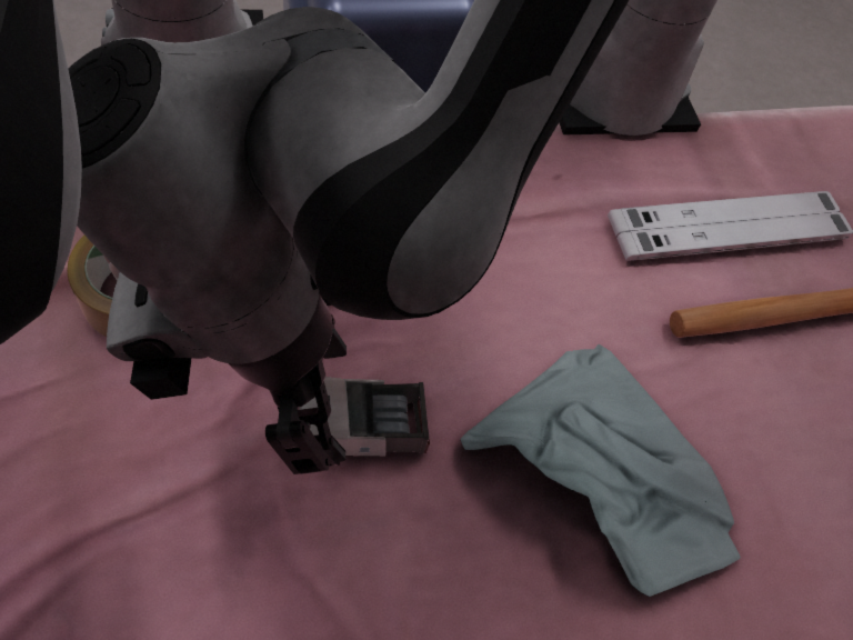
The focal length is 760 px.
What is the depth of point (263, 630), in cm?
56.6
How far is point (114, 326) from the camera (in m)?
0.46
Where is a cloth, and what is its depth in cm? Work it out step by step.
Position in the image: (596, 437)
Edge pixels: (526, 386), (692, 579)
Apparent size = √((692 − 526)² + (579 − 386)²) = 255 px
Actual size ≈ 20.8 cm
Distance = focal length × actual size ÷ apparent size = 760 × 20.8 ÷ 255 = 62.0 cm
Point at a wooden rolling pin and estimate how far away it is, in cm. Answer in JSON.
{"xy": [681, 321], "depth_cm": 73.7}
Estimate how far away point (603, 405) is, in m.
0.69
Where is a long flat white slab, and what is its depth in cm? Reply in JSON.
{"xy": [640, 232], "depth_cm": 79.8}
